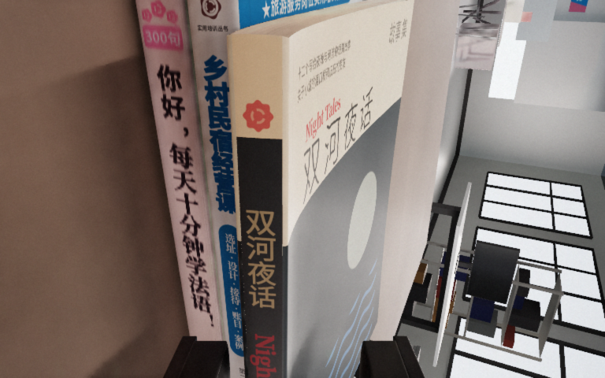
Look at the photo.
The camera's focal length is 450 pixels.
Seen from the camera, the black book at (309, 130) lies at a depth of 125 millimetres.
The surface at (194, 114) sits 137 millimetres from the camera.
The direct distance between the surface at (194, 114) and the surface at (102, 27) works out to 33 millimetres.
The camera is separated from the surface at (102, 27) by 122 millimetres.
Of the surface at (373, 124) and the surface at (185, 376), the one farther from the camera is the surface at (373, 124).
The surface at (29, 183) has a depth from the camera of 110 millimetres.
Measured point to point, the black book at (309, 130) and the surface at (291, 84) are 27 millimetres apart.
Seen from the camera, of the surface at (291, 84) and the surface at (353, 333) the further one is the surface at (353, 333).
